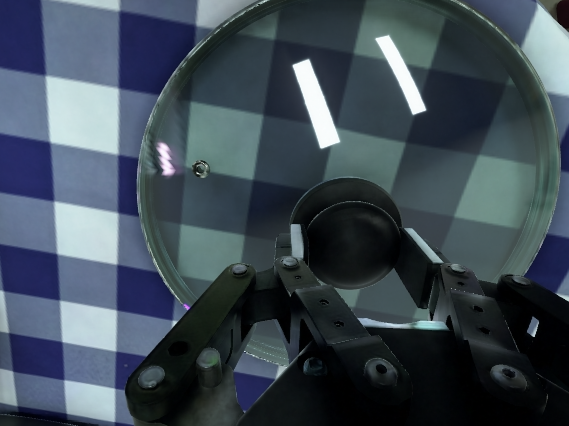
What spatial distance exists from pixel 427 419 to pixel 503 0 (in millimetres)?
198

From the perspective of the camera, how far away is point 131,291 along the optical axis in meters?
0.23

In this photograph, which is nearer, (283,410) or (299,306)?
(283,410)

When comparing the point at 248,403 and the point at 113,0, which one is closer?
the point at 113,0

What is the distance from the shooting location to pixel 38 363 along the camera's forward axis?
0.26 metres

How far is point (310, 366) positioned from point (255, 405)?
0.053ft

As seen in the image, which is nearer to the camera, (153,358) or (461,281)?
(153,358)

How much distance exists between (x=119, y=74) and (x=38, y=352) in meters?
0.23

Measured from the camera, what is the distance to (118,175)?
0.660ft

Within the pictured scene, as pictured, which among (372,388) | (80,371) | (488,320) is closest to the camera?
(372,388)

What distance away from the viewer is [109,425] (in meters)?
0.28

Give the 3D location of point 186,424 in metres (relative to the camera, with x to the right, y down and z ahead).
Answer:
(-0.021, 0.045, 0.069)

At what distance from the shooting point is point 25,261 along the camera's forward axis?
0.23 m

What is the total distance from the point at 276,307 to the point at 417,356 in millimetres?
50

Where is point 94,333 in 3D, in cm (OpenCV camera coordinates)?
(-15.0, 9.4, 24.7)

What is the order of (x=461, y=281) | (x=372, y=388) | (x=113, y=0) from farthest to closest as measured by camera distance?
(x=113, y=0) > (x=461, y=281) > (x=372, y=388)

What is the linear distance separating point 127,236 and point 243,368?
13.8 cm

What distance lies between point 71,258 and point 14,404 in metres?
0.17

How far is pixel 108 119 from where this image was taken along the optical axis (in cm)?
18.9

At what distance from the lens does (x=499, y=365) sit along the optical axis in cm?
6.9

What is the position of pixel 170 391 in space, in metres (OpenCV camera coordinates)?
(-0.024, 0.038, 0.068)

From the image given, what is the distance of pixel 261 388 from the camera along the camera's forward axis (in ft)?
0.87

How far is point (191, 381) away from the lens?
0.08 meters
